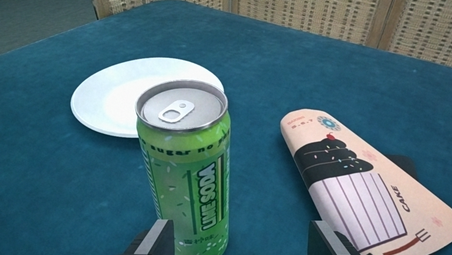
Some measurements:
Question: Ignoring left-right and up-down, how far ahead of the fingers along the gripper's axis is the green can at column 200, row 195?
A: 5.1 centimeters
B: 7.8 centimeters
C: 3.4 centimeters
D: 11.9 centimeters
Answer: A

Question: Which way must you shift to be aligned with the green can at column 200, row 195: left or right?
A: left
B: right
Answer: A

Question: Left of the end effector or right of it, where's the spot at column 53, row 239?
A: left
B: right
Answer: A

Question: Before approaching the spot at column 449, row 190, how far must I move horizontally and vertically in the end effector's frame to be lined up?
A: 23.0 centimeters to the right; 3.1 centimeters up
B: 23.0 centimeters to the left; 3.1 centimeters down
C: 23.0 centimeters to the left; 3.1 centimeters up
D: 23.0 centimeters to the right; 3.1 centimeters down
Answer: D

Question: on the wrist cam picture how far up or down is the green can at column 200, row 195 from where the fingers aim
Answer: 0.6 centimeters up

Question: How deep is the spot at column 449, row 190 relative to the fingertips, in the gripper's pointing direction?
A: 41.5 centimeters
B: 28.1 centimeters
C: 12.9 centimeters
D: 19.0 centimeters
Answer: D

